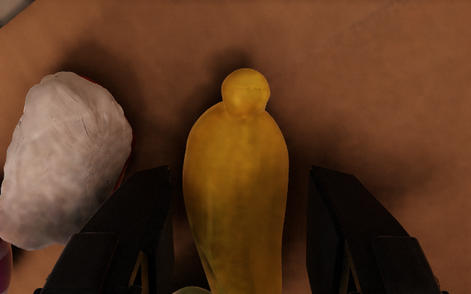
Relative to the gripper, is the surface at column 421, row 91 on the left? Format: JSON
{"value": false}
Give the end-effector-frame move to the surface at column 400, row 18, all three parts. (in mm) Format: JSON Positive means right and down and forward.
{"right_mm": 38, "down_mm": -44, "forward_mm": 17}
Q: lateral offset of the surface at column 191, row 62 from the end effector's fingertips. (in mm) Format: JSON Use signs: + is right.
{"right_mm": -12}
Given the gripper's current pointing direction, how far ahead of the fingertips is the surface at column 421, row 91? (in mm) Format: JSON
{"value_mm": 16}
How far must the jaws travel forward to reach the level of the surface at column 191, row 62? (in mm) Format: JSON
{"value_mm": 19}
